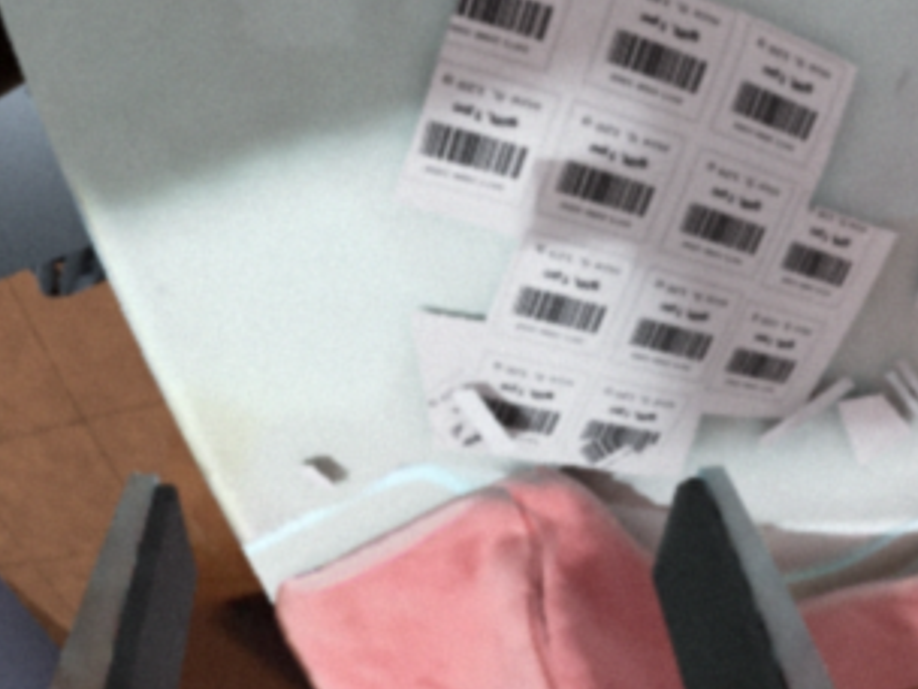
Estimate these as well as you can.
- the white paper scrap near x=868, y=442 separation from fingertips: 9 in
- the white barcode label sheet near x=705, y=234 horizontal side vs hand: Right
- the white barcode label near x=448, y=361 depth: 9 in
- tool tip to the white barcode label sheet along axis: 4 in
